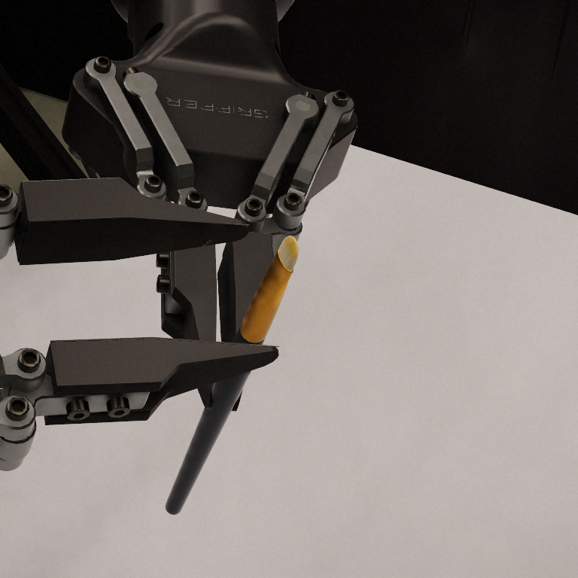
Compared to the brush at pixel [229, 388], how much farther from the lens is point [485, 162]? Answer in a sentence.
Depth difference is 1.60 m.
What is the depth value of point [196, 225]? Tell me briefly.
Around 0.48 m.
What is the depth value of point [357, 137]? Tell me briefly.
Roughly 2.20 m.
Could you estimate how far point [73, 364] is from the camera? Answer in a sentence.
It's roughly 0.45 m from the lens.
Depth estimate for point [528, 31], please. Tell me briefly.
2.04 m or so.
